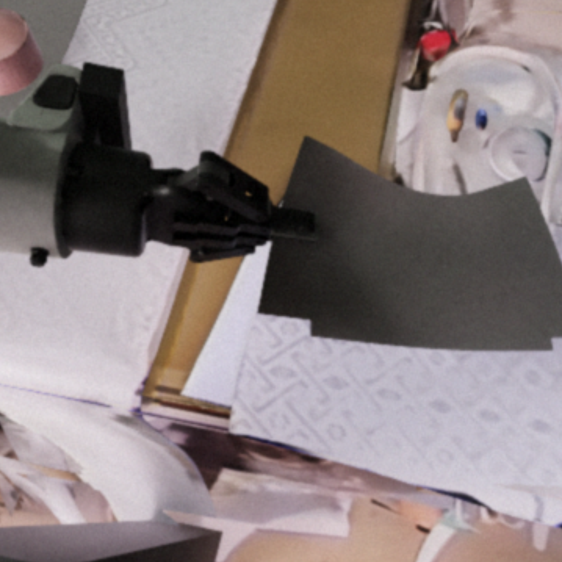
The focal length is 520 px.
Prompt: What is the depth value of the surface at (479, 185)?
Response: 0.562 m

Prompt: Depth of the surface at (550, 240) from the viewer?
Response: 0.451 m

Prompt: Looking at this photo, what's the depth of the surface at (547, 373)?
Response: 0.464 m

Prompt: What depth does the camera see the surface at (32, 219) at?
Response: 0.339 m

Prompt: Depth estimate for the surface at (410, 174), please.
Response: 0.573 m

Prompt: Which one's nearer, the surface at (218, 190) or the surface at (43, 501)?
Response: the surface at (218, 190)

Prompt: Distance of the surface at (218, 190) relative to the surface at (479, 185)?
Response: 0.348 m

